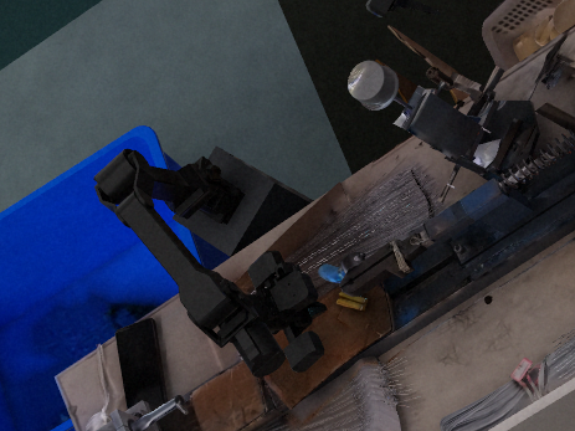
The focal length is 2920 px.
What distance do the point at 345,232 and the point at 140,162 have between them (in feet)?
1.258

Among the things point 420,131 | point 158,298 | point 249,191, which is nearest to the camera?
point 420,131

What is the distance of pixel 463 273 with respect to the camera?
4.437 meters

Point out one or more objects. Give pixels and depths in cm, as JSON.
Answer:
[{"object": "dark blue machine", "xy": [458, 273], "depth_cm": 444.2}]

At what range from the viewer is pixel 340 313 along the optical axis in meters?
4.516

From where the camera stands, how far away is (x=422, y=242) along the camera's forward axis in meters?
4.350

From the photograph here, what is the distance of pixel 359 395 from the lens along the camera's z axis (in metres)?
4.488

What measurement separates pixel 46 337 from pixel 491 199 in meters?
1.317

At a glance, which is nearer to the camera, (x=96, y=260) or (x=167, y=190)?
(x=167, y=190)

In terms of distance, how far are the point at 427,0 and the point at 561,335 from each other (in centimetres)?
129.6

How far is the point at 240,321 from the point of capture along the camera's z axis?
4309mm

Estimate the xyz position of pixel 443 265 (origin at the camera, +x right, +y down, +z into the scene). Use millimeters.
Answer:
(239, 76, 4459)

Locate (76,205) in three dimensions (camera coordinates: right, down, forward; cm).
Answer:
(-37.4, -1.8, 516.5)

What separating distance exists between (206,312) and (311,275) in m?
0.342

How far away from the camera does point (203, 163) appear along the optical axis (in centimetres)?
465.3

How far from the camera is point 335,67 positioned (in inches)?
218.29

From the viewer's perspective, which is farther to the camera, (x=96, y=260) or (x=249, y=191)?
(x=96, y=260)

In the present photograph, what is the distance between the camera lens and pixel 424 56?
471.7 cm
